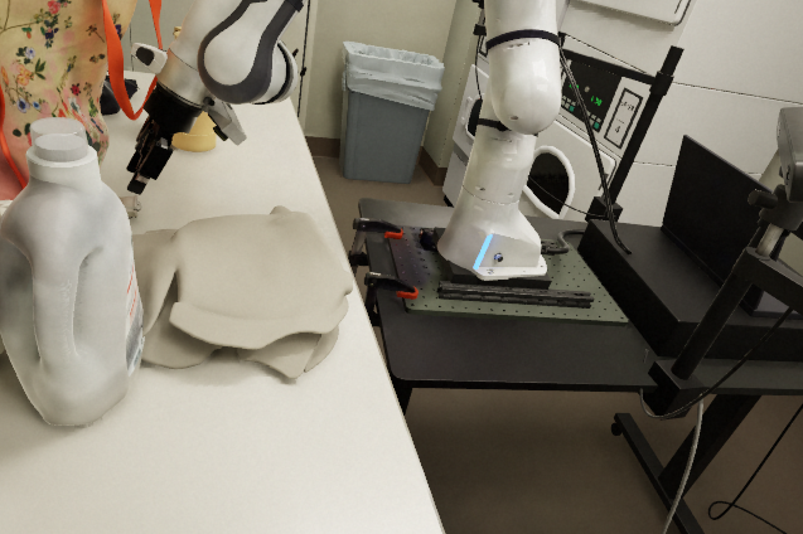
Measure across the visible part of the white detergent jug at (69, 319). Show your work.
Real size ≈ 27.6 cm
Opposite edges: (47, 161), (85, 424)
Apparent size = √((85 − 47)² + (424 − 161)²) = 266 px
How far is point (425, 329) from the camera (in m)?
0.951
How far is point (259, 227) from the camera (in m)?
0.833
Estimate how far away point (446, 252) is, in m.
1.053
